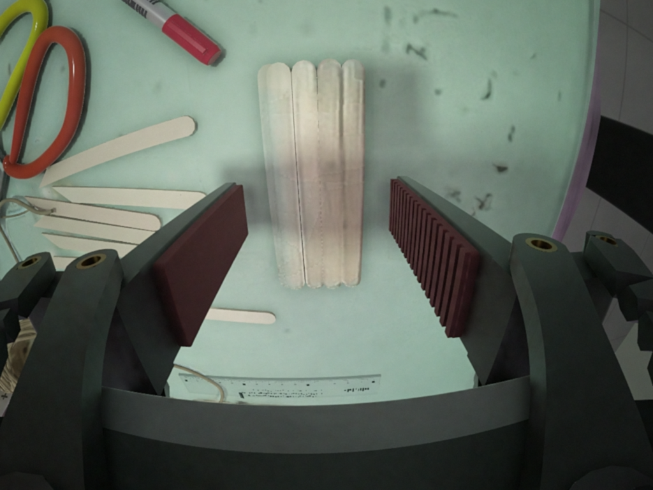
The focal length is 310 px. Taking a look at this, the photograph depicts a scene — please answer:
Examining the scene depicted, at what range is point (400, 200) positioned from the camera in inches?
4.19

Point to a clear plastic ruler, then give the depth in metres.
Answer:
(244, 388), 0.225 metres

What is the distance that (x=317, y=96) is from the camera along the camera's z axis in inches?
4.62

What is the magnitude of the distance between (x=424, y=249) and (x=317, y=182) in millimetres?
70

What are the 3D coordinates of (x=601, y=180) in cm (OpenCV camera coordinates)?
(53.4, -12.4, 43.4)

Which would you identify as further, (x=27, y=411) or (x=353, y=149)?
(x=353, y=149)

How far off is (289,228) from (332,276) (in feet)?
0.116

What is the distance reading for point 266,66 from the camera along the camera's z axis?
0.112m

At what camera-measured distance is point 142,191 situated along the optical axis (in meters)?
0.138

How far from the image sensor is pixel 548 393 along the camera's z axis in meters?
0.019

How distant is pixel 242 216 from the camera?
11.6 centimetres

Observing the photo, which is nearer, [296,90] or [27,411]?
[27,411]

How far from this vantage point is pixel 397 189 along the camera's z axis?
4.29 inches

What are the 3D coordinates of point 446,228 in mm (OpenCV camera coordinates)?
(27, -4, 67)

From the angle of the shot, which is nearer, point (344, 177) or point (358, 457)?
point (358, 457)

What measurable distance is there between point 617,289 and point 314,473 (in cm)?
4.9

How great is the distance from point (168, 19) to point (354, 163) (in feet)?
0.334

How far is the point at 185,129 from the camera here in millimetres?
124

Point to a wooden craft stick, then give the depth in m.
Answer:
(100, 197), 0.138 m
